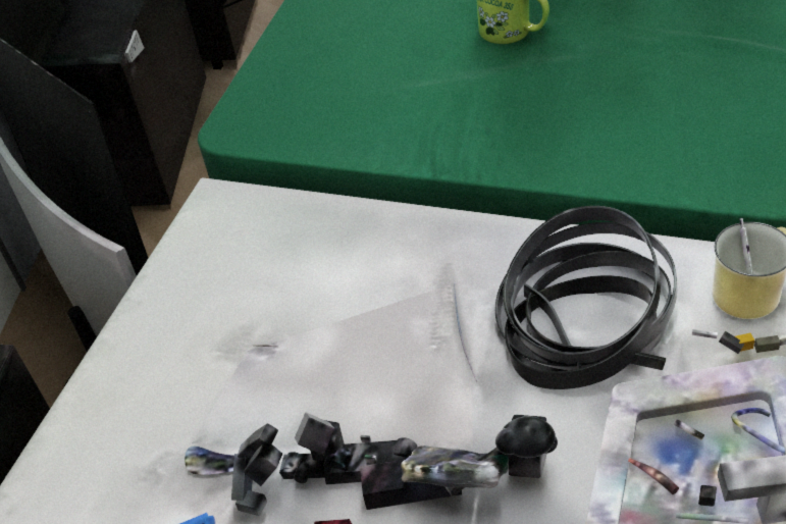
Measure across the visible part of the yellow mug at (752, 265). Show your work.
Real size ≈ 12.1 cm
Edges: (750, 318), (755, 222)
Size in pixels = √((755 - 750)² + (318 - 222)²) = 96 px
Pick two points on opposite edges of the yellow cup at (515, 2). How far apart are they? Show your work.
Real size ≈ 11.3 cm
Edges: (477, 5), (547, 0)
Size in pixels = √((547 - 477)² + (5 - 0)²) = 70 px
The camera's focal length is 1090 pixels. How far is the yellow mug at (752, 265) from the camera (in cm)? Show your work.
Distance = focal length · real size / size in pixels = 1090 · 12.1 / 96 = 137.4 cm
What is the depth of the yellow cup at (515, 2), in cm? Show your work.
Distance = focal length · real size / size in pixels = 1090 · 11.3 / 70 = 176.0 cm
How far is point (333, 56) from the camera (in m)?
1.77
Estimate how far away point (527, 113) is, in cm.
164.5
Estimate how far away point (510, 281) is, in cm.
137.8
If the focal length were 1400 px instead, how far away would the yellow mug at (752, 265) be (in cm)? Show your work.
Distance = focal length · real size / size in pixels = 1400 · 12.1 / 96 = 176.5 cm
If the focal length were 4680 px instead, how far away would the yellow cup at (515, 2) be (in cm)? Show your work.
Distance = focal length · real size / size in pixels = 4680 · 11.3 / 70 = 755.5 cm
